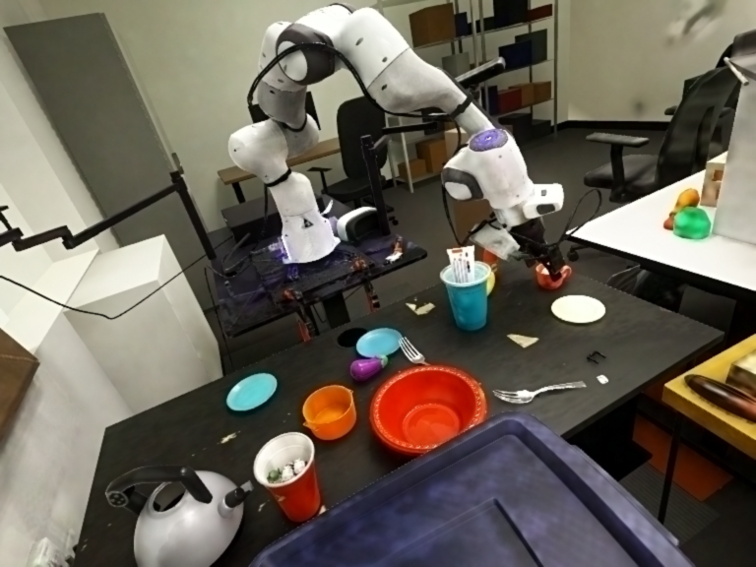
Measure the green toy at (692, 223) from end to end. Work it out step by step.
Physical size: about 9.1 cm
Edge pixels: (692, 206), (692, 239)
Apparent size = 239 - 206 = 33 px
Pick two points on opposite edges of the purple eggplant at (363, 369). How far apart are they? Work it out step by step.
Physical size: about 7.1 cm
Edge pixels: (351, 373), (386, 363)
Apparent size = sqrt((386 - 351)^2 + (373 - 363)^2) = 36 px
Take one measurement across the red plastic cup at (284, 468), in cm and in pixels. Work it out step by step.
Physical size: about 11.0 cm
Edge pixels: (280, 435), (290, 519)
Apparent size = sqrt((290 - 280)^2 + (519 - 435)^2) = 85 px
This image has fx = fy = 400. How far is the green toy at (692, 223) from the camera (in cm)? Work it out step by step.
Depth = focal length * physical size / apparent size = 400 * 9.1 / 33 = 110.3 cm
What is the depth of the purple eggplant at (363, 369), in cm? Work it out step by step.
Depth = focal length * physical size / apparent size = 400 * 7.1 / 36 = 78.9 cm
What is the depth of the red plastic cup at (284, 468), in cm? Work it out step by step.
Depth = focal length * physical size / apparent size = 400 * 11.0 / 85 = 51.8 cm
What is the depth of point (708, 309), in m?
1.81
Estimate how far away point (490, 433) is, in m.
0.45
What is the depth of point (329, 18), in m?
0.74
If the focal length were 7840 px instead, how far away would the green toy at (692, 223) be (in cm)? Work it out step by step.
Depth = focal length * physical size / apparent size = 7840 * 9.1 / 33 = 2161.9 cm
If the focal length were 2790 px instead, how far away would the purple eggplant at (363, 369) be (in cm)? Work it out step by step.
Depth = focal length * physical size / apparent size = 2790 * 7.1 / 36 = 550.2 cm
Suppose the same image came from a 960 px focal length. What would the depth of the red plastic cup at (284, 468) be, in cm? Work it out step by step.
Depth = focal length * physical size / apparent size = 960 * 11.0 / 85 = 124.2 cm
